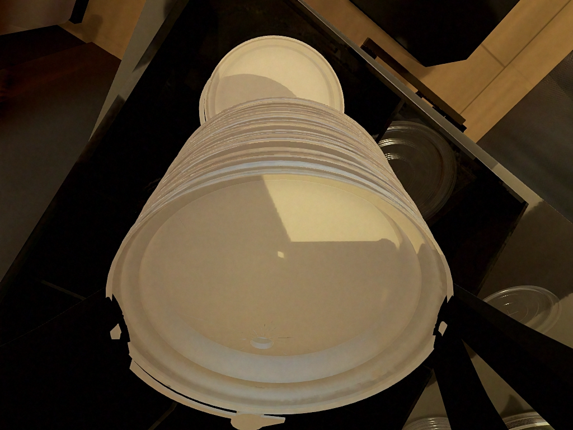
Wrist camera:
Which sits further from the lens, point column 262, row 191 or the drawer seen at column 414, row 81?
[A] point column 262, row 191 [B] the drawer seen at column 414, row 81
B

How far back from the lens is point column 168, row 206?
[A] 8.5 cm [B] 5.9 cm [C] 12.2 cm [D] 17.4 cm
A

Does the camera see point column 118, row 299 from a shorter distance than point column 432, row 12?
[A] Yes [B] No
A

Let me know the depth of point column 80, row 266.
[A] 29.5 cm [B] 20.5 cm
B

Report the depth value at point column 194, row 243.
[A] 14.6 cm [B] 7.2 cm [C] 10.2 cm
C

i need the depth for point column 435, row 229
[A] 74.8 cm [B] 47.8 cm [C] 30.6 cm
C

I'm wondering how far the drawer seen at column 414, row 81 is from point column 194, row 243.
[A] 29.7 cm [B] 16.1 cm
A

